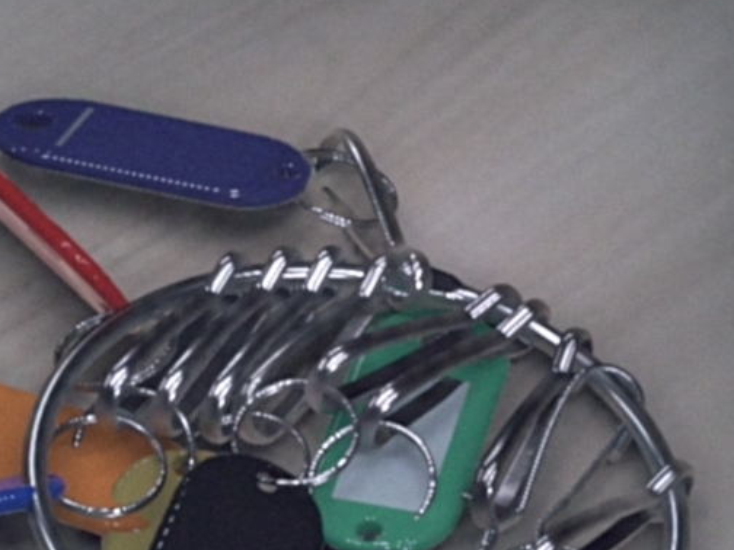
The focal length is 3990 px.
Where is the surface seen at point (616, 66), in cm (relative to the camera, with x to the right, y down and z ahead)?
(3.8, -3.2, 60.4)

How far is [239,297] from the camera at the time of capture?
561 mm

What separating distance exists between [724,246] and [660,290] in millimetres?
13

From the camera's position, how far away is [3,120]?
0.583m

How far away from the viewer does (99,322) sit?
21.53 inches

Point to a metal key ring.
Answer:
[398,445]

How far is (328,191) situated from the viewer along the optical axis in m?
0.584

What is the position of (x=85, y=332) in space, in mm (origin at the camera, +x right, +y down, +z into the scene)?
(-40, 8, 564)

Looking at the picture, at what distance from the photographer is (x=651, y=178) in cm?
58.8

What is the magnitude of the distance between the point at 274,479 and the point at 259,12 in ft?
0.332

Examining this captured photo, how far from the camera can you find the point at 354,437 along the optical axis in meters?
0.537

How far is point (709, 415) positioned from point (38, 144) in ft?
0.343

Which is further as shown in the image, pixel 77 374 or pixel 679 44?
pixel 679 44

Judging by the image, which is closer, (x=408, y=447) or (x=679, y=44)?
(x=408, y=447)

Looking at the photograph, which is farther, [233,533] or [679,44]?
[679,44]

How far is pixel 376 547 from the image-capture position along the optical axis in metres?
0.530

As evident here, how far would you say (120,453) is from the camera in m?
0.543

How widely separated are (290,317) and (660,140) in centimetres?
7.3
